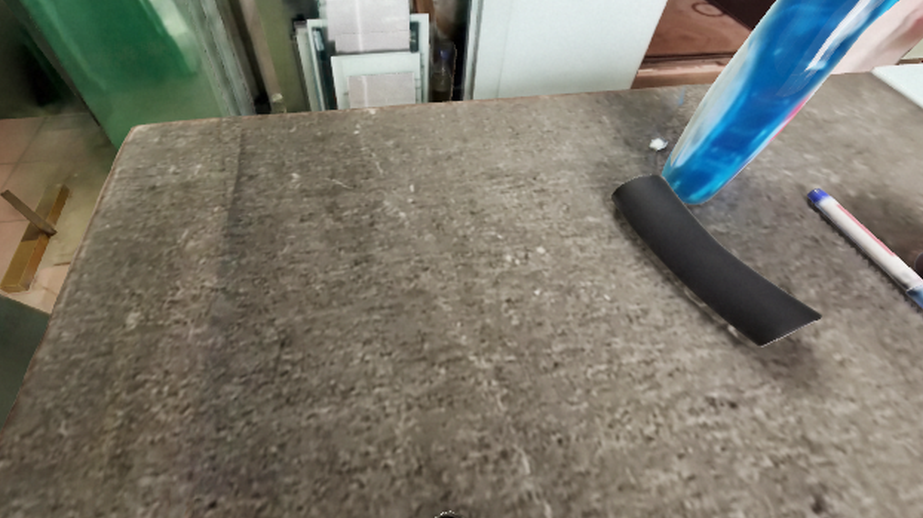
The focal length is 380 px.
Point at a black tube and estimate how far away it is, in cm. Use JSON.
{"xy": [652, 195], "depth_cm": 26.6}
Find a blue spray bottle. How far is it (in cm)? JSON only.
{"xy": [807, 51], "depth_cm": 20.8}
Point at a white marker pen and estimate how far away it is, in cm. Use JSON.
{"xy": [856, 230], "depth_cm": 27.7}
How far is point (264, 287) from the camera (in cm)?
25.4
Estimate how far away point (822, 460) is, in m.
0.20
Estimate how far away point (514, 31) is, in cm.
107.5
